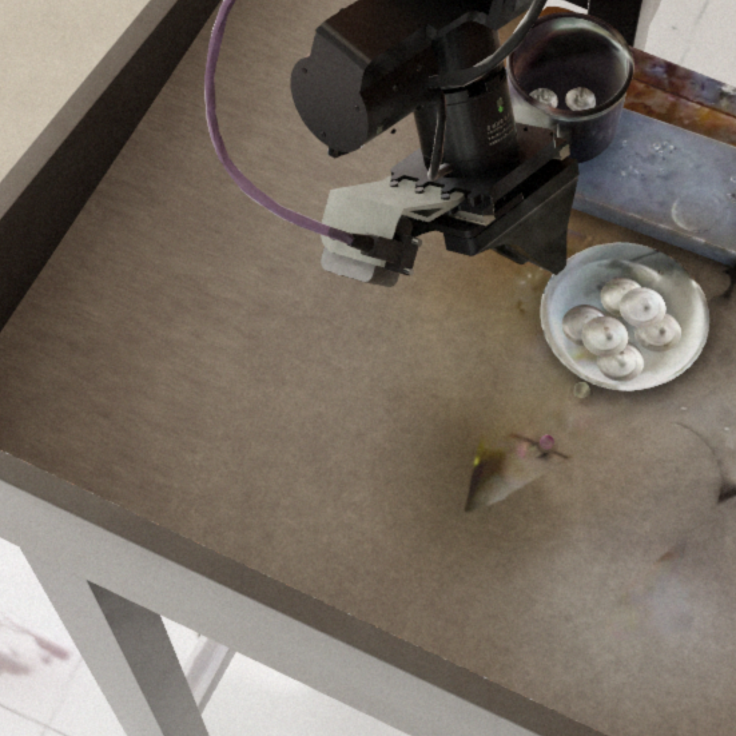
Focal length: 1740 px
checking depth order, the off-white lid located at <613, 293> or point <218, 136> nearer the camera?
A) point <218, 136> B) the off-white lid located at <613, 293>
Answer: A) point <218, 136>
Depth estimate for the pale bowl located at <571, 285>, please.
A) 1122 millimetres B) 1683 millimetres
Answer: A) 1122 millimetres
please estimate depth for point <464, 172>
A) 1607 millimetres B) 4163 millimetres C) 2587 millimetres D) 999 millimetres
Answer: D) 999 millimetres
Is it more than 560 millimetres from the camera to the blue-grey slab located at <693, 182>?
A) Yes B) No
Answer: A) Yes
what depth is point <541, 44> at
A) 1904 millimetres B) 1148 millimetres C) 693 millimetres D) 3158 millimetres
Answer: B) 1148 millimetres
